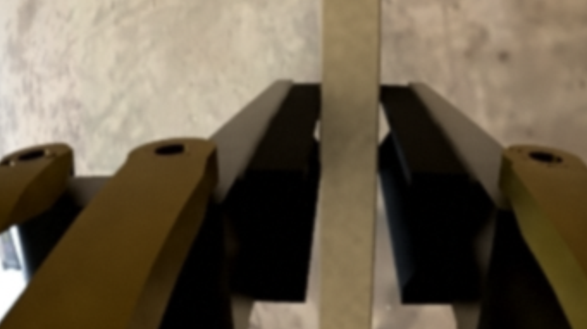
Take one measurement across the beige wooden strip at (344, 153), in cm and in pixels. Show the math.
Actual size ~ 1.4 cm
Edge pixels: (318, 153), (378, 154)
Apparent size = sqrt((378 - 318)**2 + (154 - 153)**2) = 60 px
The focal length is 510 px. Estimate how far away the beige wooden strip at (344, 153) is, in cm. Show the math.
Depth = focal length * actual size / apparent size = 510 * 1.4 / 60 = 11.9 cm
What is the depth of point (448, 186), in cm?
6.4
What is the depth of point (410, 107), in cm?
9.9
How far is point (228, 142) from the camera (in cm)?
7.3
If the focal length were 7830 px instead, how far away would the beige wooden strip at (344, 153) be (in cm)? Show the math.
Depth = focal length * actual size / apparent size = 7830 * 1.4 / 60 = 182.7 cm
